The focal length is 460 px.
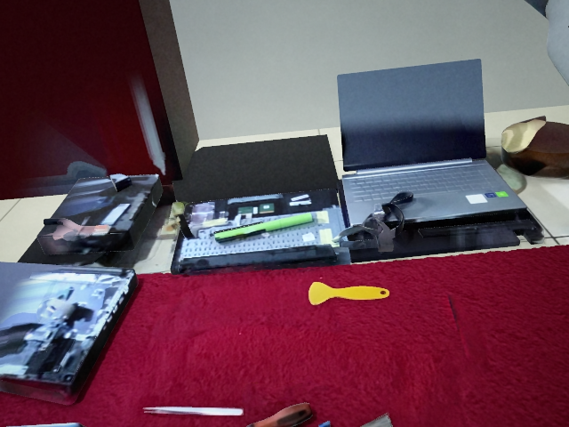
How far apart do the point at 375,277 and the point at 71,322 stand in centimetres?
49.2

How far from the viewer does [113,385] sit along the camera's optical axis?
644 mm

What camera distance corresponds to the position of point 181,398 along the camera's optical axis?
614 millimetres

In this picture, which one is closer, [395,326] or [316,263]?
[395,326]

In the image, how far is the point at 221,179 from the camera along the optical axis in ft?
3.694

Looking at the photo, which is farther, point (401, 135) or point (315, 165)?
point (315, 165)

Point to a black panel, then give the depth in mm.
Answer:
(252,166), 1167 mm

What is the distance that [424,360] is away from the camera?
627 millimetres

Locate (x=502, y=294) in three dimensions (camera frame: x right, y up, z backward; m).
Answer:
(0.340, -0.127, -0.715)

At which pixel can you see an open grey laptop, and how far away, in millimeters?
[387, 120], 1014 millimeters

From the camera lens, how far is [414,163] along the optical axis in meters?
1.015

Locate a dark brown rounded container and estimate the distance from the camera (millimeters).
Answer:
[525,143], 971 millimeters

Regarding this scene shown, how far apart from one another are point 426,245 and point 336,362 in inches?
11.92

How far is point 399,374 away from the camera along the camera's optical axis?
61.3 centimetres

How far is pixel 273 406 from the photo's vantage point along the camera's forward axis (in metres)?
0.592

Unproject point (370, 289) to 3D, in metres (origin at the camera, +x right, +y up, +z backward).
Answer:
(0.140, -0.124, -0.749)

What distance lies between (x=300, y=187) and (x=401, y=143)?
0.797ft

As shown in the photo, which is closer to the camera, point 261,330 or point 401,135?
point 261,330

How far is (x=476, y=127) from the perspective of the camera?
39.39 inches
